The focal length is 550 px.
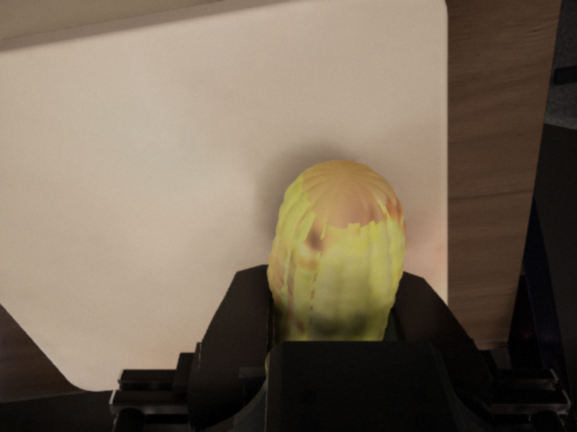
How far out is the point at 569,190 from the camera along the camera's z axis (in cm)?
92.5

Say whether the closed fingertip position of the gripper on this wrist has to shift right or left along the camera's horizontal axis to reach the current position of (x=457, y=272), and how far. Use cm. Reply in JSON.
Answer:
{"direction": "right", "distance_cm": 9.5}

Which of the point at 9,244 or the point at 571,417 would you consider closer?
the point at 9,244

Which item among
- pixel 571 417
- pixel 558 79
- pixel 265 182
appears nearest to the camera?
pixel 265 182

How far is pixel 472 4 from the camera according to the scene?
226 mm

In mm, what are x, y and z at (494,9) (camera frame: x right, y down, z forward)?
(85, -86, 228)

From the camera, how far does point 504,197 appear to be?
0.986ft

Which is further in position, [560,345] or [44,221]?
[560,345]

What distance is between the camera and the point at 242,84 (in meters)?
0.132

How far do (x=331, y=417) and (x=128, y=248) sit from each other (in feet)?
0.366

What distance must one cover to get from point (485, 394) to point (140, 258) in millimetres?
110

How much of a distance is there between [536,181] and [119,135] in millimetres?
905

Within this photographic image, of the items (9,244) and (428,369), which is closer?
(428,369)

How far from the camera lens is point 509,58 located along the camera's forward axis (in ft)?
0.798

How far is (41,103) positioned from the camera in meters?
0.135

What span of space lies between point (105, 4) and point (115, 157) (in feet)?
0.160

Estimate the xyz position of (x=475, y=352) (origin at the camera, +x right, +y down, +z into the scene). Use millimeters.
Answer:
(41, 30, 120)

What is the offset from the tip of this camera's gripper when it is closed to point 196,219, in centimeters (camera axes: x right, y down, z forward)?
(-3.8, -2.1, 0.1)

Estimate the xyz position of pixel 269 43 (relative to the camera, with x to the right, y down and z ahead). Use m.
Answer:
(-0.004, -0.039, 0.125)

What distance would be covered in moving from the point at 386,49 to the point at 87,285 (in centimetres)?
12.3

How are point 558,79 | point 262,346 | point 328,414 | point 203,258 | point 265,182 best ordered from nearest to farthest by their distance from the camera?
point 328,414, point 262,346, point 265,182, point 203,258, point 558,79

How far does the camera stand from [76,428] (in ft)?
1.866

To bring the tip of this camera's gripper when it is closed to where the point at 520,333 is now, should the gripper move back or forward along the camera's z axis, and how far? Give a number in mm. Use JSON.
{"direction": "forward", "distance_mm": 249}

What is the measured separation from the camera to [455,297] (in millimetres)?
362

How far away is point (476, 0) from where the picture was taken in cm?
22.5

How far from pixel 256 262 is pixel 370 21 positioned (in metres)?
0.085

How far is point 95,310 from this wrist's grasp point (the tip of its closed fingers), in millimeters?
86
